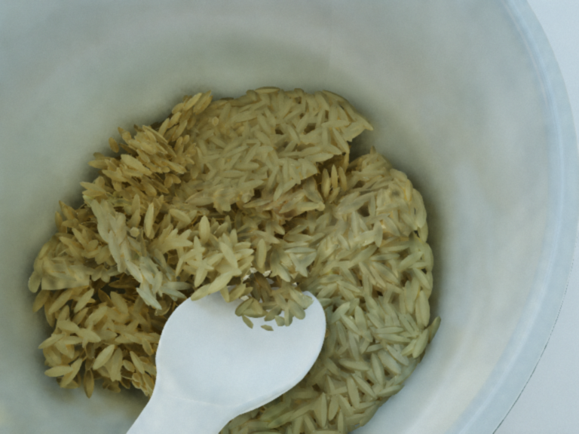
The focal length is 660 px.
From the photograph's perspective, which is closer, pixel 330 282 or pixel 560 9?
pixel 330 282

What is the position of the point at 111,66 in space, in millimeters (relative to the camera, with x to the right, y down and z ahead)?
(-44, -37, 163)

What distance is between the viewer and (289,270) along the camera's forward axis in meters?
0.157

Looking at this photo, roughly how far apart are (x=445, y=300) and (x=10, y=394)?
0.319 feet

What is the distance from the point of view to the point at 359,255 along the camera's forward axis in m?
0.154

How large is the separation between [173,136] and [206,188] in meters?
0.017

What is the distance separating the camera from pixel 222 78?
174 mm

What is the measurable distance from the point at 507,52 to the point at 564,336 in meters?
0.096

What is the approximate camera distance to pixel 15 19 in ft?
0.439

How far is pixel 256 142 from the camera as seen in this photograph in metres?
0.170

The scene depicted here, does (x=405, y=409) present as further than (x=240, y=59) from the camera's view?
No

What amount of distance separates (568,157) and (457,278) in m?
0.058

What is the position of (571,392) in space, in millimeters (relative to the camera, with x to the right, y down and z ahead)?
(71, 44, 166)

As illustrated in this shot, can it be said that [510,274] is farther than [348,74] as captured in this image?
No

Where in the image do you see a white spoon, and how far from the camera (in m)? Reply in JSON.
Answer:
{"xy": [209, 386], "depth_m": 0.134}

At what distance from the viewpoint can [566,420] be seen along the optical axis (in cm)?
16.4

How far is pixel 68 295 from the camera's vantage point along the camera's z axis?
157mm

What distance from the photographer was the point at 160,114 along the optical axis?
0.583 ft
